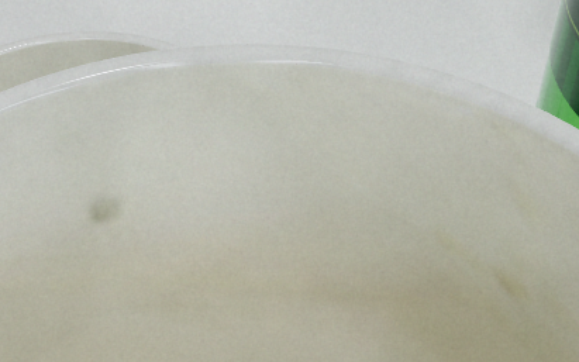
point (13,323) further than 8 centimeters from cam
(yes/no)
Yes

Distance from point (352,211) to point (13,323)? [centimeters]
3.8 centimeters

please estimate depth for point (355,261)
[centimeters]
13.3 centimeters

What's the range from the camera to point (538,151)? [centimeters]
10.5 centimeters

